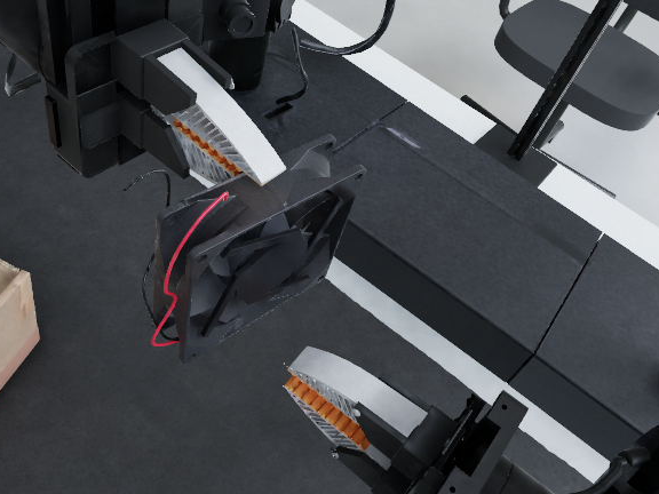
How much extra depth does the spot at (570, 329) have over the black cooling fan at (249, 245)? Measure in inches. No need to be exact. Number only.
13
How much extra depth does the spot at (343, 110) have over the spot at (248, 414)? Measure in inches. No need to be exact. Number only.
9
How much extra depth does the spot at (241, 379) have over the spot at (134, 492)? Measure in inches. No need to be exact. Number only.
3
How much extra depth does the spot at (376, 149) have over the spot at (229, 428)? Measure in inches. No need to be exact. Number only.
8
How far apart, point to point, are the black cooling fan at (249, 245) and the spot at (134, 492)? Measure in inches. No need to be exact. Number only.
10
